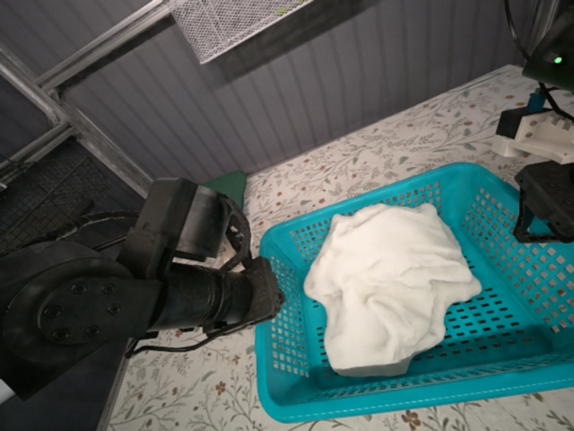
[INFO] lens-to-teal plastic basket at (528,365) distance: 20.5 cm
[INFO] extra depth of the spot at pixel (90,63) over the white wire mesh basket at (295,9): 10.4 cm
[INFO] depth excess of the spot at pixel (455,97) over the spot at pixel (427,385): 43.0 cm
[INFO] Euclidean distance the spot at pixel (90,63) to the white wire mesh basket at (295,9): 48.8 cm
